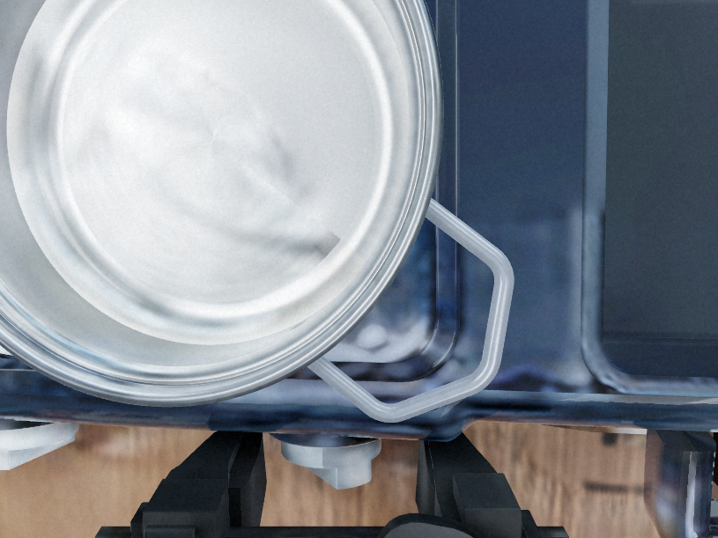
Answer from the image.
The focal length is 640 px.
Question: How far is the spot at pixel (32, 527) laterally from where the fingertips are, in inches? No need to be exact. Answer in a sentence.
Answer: The off-center distance of the spot at pixel (32, 527) from the gripper centerline is 4 in left.

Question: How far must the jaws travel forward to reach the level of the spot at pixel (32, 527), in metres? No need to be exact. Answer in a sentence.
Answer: Projected onto the approach axis, the distance from the fingertips to the spot at pixel (32, 527) comes to 0.03 m.

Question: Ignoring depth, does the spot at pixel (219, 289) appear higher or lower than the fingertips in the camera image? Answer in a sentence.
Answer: The spot at pixel (219, 289) is higher in the camera image.

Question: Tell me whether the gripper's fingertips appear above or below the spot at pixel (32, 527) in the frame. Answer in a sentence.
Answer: The gripper's fingertips appear above the spot at pixel (32, 527) in the frame.

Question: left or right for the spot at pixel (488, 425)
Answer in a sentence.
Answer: For alignment with the spot at pixel (488, 425), the direction of travel is right.

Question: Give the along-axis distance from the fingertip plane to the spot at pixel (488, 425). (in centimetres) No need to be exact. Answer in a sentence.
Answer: To be level with the spot at pixel (488, 425), the gripper must still advance 1 cm.

